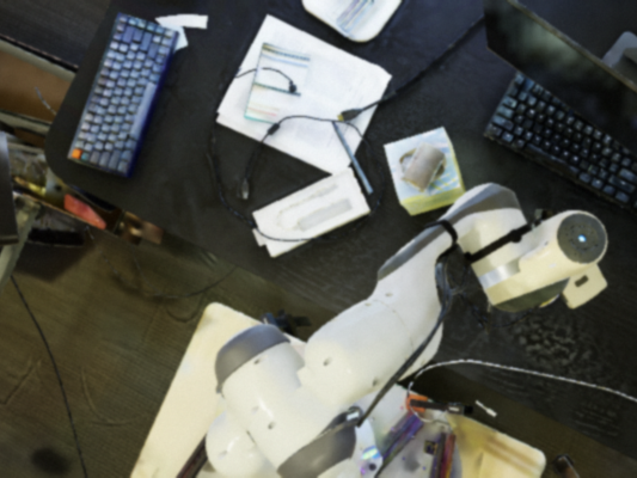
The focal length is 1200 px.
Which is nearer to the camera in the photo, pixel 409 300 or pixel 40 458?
pixel 409 300

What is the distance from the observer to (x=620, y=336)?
2.12m

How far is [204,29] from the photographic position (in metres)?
2.38

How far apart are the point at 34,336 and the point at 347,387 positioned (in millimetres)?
1890

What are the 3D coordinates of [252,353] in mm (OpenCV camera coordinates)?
(-81, 141, 1477)

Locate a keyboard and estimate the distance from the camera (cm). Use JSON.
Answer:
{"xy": [112, 91], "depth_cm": 235.9}

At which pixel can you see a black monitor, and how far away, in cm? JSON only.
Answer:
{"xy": [630, 109], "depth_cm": 185.9}

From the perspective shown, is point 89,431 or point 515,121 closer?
point 515,121

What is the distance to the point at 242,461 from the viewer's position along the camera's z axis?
5.007 ft

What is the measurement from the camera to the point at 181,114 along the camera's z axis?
93.09 inches

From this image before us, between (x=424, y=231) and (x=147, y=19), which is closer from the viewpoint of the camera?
(x=424, y=231)

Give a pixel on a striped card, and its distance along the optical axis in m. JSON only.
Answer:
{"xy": [268, 99], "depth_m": 2.316}

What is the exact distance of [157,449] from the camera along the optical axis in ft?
7.39

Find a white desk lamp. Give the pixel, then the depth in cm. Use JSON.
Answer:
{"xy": [377, 28], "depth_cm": 228.8}

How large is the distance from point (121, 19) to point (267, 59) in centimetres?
30.7

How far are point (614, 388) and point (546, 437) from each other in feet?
2.46

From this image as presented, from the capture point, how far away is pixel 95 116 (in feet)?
7.74

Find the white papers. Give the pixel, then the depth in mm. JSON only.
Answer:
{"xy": [326, 77], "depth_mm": 2302}

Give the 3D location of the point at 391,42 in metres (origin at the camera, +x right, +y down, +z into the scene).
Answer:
(0.139, -0.375, 2.286)

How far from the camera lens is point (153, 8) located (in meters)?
2.41

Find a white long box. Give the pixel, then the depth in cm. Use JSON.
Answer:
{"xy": [306, 214], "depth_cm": 226.1}

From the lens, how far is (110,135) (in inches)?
92.45

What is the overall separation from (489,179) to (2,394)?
157.8cm
